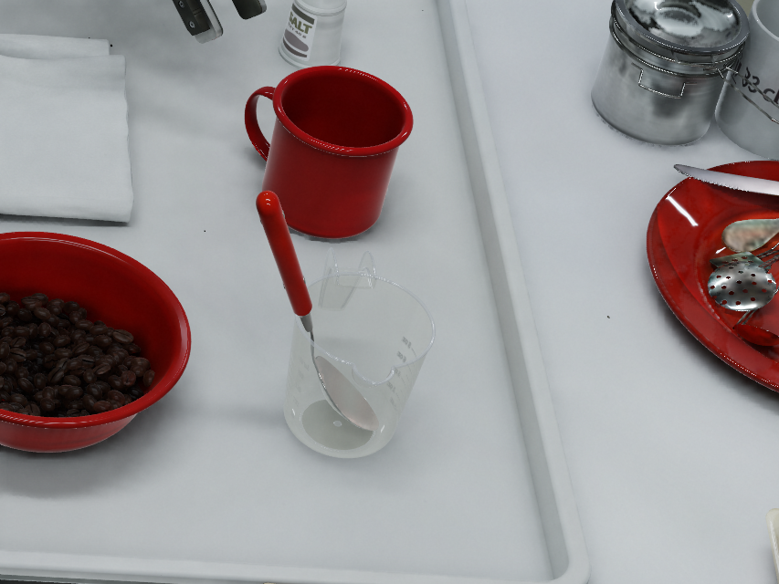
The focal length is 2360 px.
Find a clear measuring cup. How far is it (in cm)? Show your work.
Location: (364, 338)
Edges: (311, 448), (385, 278)
Size in the image = √((385 - 311)² + (448 - 278)²) = 185 px
Actual size ≈ 10.9 cm
Distance from the camera = focal length × actual size / size in the image = 2360 × 10.9 / 185 = 139.0 cm
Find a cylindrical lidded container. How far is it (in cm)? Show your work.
Location: (652, 105)
Edges: (599, 65), (710, 123)
Size in the image = √((710 - 599)² + (123 - 65)²) = 125 px
Actual size ≈ 9.2 cm
Distance from the camera = focal length × actual size / size in the image = 2360 × 9.2 / 125 = 173.7 cm
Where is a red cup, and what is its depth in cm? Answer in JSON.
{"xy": [352, 160], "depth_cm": 149.1}
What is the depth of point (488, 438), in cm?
142.9
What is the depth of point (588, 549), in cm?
138.3
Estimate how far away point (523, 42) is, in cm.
177.5
